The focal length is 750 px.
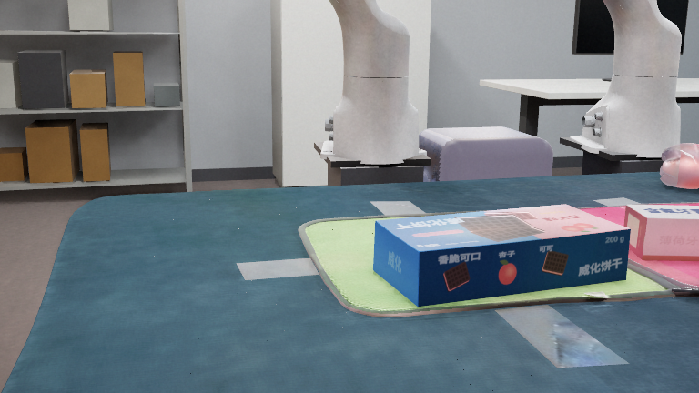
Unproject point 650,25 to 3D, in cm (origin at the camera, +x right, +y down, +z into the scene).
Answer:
(51.6, -29.3, 128.3)

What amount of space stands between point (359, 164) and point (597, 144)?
479mm

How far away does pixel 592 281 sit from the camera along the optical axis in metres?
0.668

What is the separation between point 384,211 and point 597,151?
0.595 m

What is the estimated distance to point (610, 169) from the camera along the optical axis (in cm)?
134.9

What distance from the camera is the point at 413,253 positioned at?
0.611m

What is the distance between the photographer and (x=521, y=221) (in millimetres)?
694

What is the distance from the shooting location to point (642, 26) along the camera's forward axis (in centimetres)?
128.8

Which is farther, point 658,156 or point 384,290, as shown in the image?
point 658,156

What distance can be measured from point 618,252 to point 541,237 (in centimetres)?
8.3

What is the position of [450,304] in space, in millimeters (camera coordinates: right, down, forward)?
(84, 90, 621)

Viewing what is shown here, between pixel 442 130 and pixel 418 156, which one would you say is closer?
pixel 418 156

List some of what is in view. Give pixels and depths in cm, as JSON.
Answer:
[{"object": "green cloth", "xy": [360, 294], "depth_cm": 64.2}]

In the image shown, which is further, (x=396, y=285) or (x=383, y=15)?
(x=383, y=15)

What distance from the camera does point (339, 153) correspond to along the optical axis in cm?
125.7

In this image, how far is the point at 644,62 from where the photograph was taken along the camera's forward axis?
4.266 feet

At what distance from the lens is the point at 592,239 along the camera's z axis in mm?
658

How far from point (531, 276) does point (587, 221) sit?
0.310 feet
